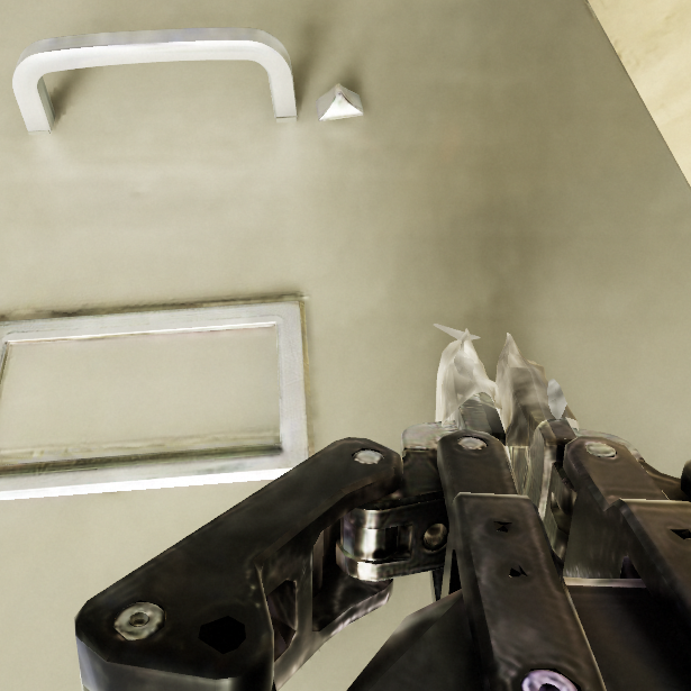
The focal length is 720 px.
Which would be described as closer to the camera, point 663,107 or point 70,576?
point 70,576

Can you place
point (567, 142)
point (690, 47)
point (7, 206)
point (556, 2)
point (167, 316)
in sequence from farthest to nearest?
point (690, 47) > point (556, 2) > point (567, 142) > point (7, 206) > point (167, 316)

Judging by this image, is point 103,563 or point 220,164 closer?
point 103,563

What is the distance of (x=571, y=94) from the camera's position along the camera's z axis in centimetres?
26.8

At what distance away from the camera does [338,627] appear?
0.12 metres

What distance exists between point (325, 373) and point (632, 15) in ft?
1.37

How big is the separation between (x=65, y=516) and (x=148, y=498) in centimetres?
1.9

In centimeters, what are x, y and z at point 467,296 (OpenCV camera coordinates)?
(3.6, -1.4, 20.9)

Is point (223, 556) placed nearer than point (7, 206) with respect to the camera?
Yes

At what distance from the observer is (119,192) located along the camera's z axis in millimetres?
235

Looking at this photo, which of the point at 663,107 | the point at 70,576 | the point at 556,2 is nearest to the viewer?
the point at 70,576

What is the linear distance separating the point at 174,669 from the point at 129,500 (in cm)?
10.0

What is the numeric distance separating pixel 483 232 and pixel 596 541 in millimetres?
132

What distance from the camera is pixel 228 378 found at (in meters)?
0.19

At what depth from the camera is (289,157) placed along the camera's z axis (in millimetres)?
246

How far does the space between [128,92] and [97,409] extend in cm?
13.8

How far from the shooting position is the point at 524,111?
26.2 centimetres

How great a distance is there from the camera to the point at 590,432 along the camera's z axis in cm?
14.5

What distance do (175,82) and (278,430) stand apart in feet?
0.52

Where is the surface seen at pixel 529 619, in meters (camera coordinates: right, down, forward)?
(0.020, 0.030, 0.080)

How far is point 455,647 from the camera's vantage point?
3.35 inches

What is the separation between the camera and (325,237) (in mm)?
223

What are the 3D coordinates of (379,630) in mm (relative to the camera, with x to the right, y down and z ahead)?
(7, 60, 153)
